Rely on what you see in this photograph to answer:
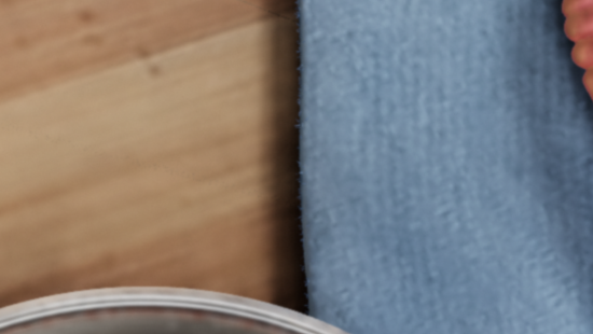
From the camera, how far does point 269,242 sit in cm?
16.6

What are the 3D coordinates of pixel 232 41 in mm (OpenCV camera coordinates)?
(-12, -23, 168)

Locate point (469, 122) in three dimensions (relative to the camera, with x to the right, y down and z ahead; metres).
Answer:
(0.030, -0.008, 0.166)

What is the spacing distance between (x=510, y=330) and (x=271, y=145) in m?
0.052

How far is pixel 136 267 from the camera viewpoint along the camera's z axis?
161 millimetres

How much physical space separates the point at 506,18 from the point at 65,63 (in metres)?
0.078

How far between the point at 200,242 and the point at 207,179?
11mm

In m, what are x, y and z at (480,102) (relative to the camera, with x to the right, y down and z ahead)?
(0.032, -0.011, 0.167)

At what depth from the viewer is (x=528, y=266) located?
0.166 meters

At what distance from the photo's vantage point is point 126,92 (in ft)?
0.537

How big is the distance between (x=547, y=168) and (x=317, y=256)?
4.4cm

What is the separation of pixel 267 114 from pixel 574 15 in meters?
0.054

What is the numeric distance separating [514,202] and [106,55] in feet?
0.249

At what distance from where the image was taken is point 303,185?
16.1 centimetres

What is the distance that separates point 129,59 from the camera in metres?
0.165

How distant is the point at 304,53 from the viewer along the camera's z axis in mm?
163

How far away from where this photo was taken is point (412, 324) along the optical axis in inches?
6.30

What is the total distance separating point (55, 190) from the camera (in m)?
0.160
